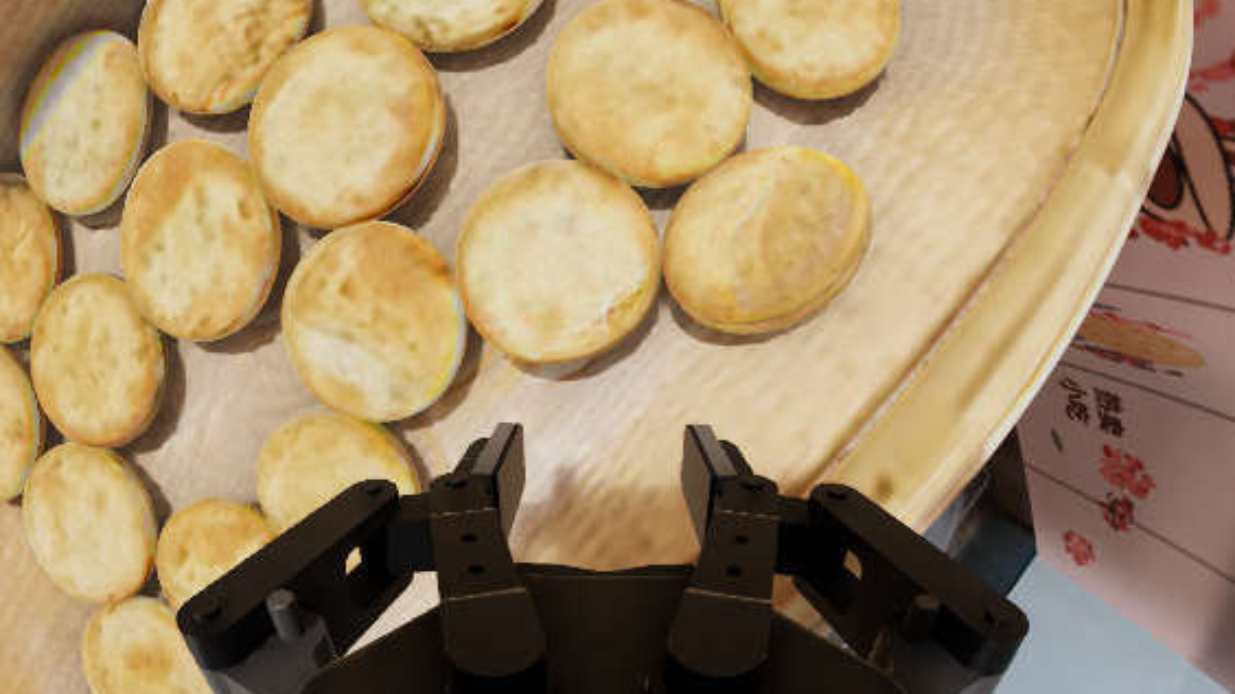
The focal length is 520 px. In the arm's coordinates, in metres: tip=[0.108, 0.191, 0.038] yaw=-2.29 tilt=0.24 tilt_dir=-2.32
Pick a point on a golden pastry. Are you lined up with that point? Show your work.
Golden pastry: pixel (95, 544)
Where the gripper would land: (546, 359)
Error right in the image ≈ -0.269 m
Error up in the image ≈ -0.080 m
Image right, in the arm's axes = (cos(yaw), sin(yaw)) = (cos(-2.29), sin(-2.29)) = (-0.659, -0.752)
Image up, in the arm's axes = (-sin(yaw), cos(yaw)) = (0.752, -0.659)
Move = error right × image right + error up × image up = -0.269 × (-0.659, -0.752) + (-0.080) × (0.752, -0.659) = (0.117, 0.255) m
Target = tip + move = (0.108, 0.191) + (0.117, 0.255) = (0.225, 0.446) m
Length of the move = √(0.117² + 0.255²) = 0.281 m
Lined up (within 0.02 m)? 0.281 ≥ 0.02, so no
